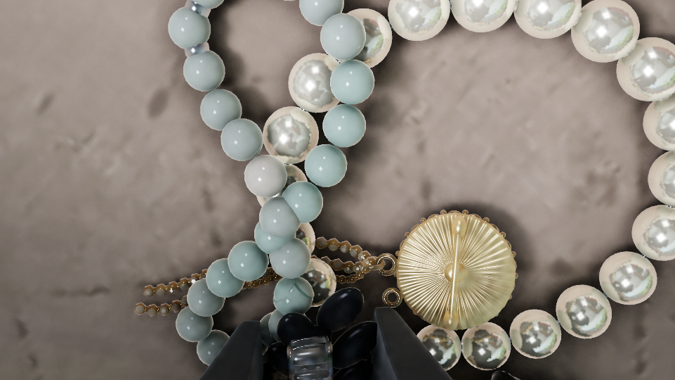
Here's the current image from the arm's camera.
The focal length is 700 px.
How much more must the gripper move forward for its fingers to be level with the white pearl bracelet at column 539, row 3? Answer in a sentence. The axial distance from the jaws to the white pearl bracelet at column 539, row 3 is 1.1 cm.
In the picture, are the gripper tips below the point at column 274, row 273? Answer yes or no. Yes.
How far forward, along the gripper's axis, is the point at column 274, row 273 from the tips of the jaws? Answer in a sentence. The fingertips would draw level with the point at column 274, row 273 after a forward move of 0.7 cm.
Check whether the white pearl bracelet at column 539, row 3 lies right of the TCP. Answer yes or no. yes
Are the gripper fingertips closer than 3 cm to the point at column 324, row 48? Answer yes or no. no
